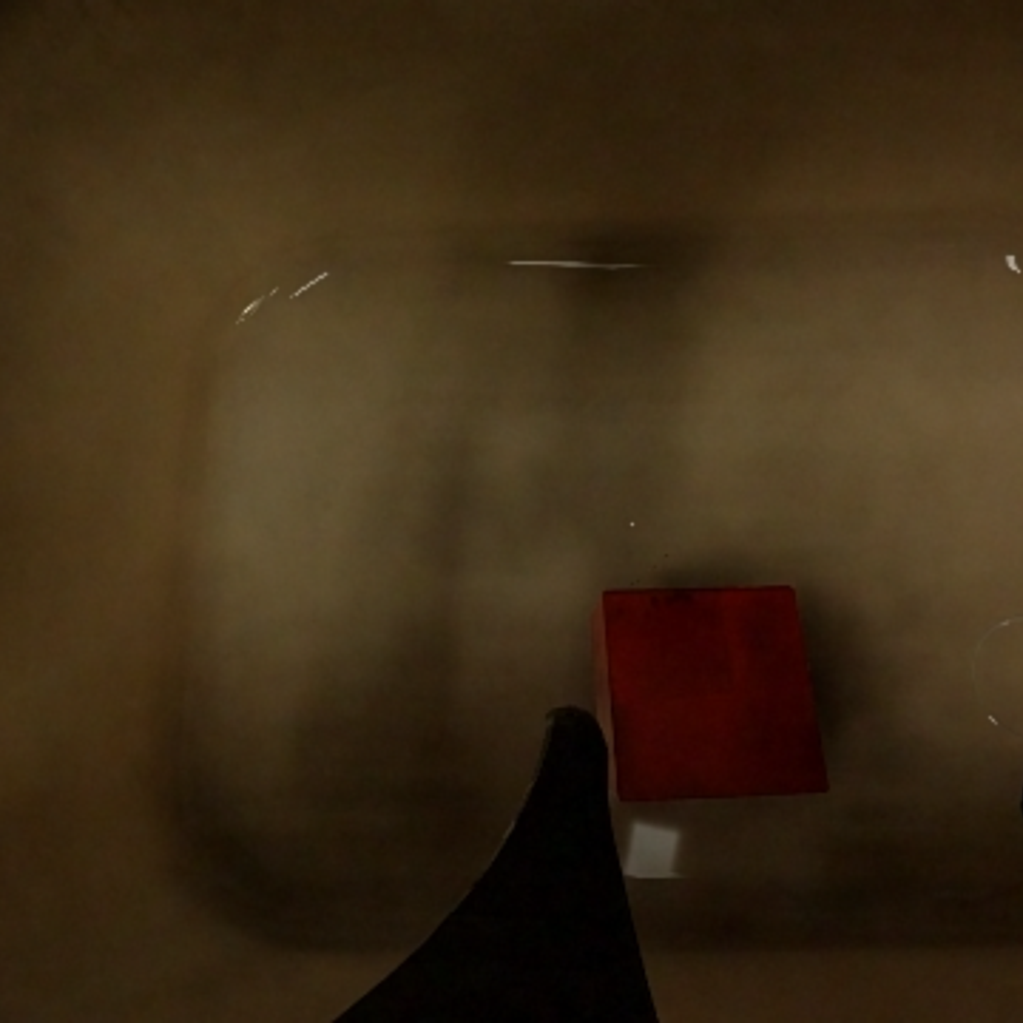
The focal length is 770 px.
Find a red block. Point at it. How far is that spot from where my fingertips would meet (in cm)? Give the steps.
Where the fingertips would meet: pixel (812, 753), depth ≈ 11.6 cm
Red block: pixel (680, 674), depth ≈ 18.7 cm
Ahead = object depth - fingertip depth = 18.7 - 11.6 = 7.1 cm
Right of the fingertips ≈ -0.4 cm
Down from the fingertips ≈ 0.3 cm
Total distance = √(ahead² + right² + down²) = √(7.1² + (-0.4)² + 0.3²) = 7.1 cm
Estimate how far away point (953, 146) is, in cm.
23.0
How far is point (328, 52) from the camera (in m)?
0.20
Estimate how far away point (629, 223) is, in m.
0.26
